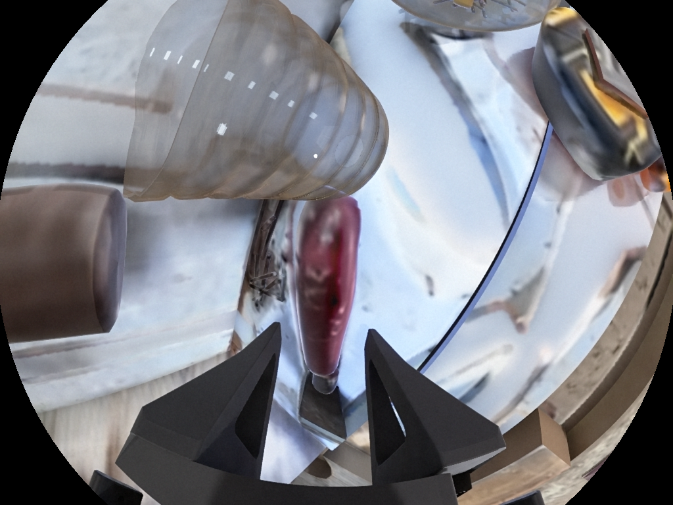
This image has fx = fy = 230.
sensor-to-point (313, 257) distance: 102 mm
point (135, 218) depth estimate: 87 mm
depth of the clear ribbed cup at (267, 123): 42 mm
